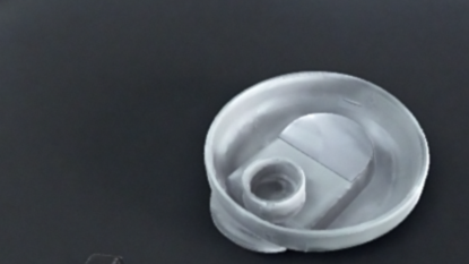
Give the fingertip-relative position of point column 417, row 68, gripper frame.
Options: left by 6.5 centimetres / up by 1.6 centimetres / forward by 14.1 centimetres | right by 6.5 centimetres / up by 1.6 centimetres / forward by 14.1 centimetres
right by 6.5 centimetres / up by 1.6 centimetres / forward by 14.1 centimetres

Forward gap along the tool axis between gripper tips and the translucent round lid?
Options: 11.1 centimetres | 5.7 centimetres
5.7 centimetres

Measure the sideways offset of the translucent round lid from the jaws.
Left by 0.8 centimetres

